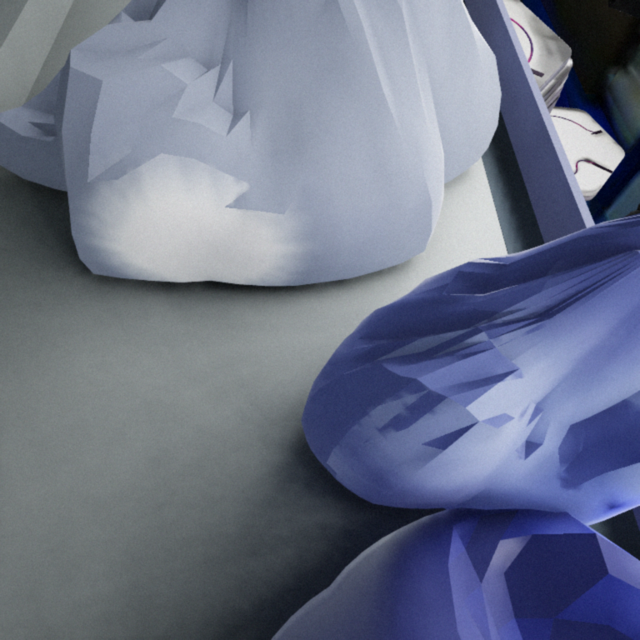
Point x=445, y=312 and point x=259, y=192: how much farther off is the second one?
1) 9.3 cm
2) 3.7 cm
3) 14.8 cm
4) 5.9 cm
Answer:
1
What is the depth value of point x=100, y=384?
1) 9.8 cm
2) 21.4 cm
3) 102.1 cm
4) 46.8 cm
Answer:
2
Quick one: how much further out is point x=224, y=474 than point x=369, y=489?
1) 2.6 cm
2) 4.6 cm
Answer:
2
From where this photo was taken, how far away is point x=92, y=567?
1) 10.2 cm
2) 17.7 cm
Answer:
2
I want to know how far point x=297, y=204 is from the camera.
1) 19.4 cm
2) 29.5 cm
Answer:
1
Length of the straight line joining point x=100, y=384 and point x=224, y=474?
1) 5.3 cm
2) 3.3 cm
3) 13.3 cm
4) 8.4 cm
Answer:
4
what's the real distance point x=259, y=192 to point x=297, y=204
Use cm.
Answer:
1.9 cm
